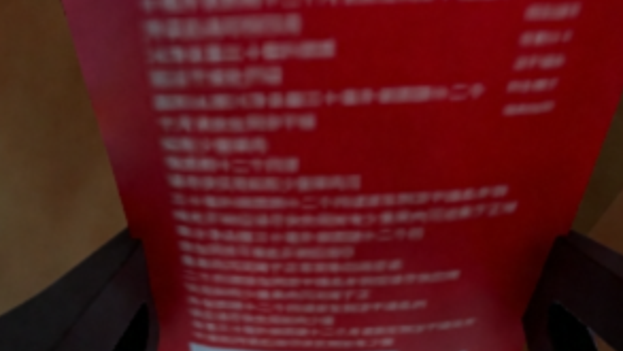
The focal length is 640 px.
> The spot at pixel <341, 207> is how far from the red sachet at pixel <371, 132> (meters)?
around 0.012 meters
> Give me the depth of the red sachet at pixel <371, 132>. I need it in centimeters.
around 8.0 centimeters
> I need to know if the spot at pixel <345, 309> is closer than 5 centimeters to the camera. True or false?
false
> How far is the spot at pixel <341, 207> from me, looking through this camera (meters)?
around 0.087 meters
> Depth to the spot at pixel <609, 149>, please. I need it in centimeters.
around 19.9 centimeters
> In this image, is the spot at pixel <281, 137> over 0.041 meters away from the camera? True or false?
true
